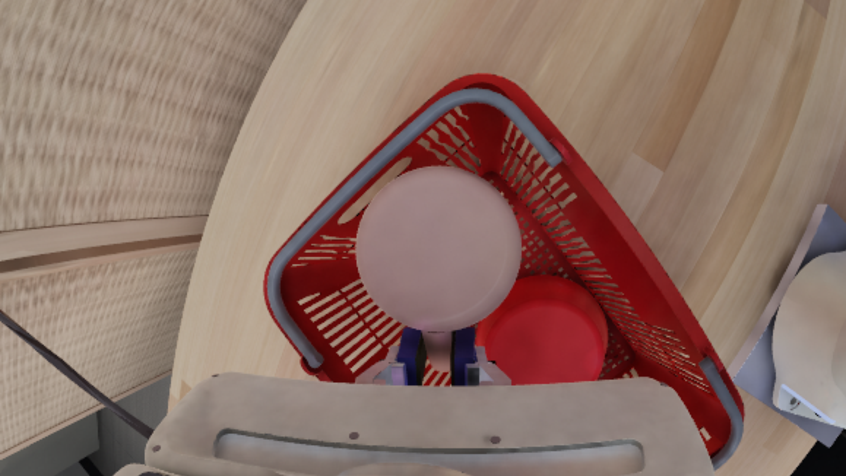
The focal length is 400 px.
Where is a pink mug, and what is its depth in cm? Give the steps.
Pixel: (431, 221)
Opposite edges: (387, 315), (489, 183)
Span in pixels = sqrt((489 - 387)**2 + (315 - 183)**2) = 167 px
Real span ~ 7.7 cm
Depth = focal length * real span / span in pixels = 400 * 7.7 / 167 = 18.4 cm
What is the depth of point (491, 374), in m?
0.172
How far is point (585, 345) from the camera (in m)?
0.295
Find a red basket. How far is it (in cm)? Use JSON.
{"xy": [664, 304], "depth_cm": 20.1}
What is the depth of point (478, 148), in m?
0.279
